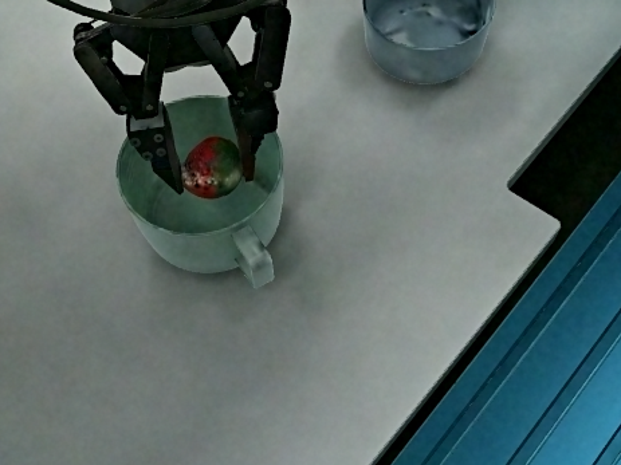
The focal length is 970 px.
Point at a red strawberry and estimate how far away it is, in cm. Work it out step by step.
Location: (209, 177)
Edge pixels: (211, 136), (211, 199)
Size in pixels = 199 - 136 = 63 px
True size: about 4.4 cm
Depth = focal length * true size / size in pixels = 970 * 4.4 / 63 = 67.7 cm
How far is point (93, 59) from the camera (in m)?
0.61
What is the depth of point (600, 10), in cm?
85.2
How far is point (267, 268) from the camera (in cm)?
69.3
